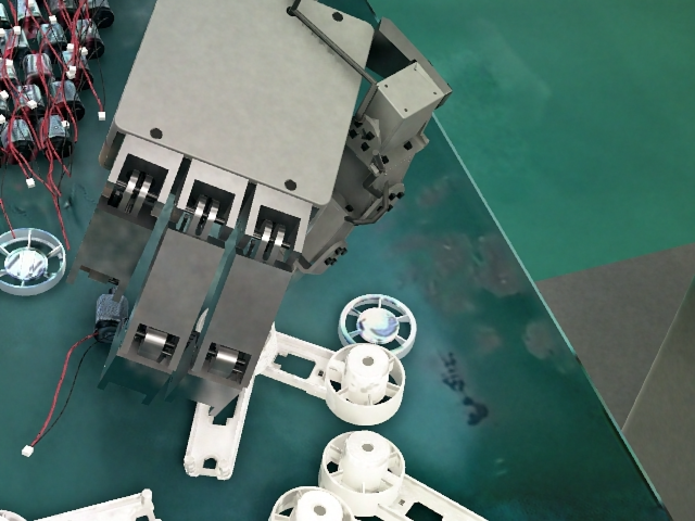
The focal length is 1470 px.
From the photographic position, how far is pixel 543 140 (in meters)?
1.904

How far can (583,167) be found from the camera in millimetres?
1881

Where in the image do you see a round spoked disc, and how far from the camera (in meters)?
[27,259], 0.753 meters

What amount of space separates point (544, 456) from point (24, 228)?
0.944 ft

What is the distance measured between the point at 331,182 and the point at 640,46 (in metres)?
1.508

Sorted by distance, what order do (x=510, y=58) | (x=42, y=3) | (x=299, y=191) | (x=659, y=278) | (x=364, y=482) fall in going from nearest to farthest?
(x=299, y=191) < (x=364, y=482) < (x=42, y=3) < (x=659, y=278) < (x=510, y=58)

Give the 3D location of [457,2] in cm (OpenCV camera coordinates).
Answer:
(15.4, -36.0, 205.9)

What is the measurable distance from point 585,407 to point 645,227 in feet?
3.693

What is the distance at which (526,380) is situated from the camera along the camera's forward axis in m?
0.742

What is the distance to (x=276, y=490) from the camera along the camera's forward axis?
0.685 metres

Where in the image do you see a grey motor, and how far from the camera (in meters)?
(104, 304), 0.727 meters

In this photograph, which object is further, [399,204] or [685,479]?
[685,479]

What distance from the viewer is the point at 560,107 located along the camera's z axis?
6.386 feet

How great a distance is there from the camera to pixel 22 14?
2.797 feet

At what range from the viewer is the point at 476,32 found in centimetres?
202.4

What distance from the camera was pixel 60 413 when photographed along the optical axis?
0.699 metres

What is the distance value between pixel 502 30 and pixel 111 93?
1264 mm

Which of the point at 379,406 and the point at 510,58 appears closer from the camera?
the point at 379,406

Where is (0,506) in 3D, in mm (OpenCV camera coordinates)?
(-156, 111, 664)

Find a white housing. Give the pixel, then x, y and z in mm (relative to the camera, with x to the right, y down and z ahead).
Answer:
[204, 443], at (-67, 86, 692)
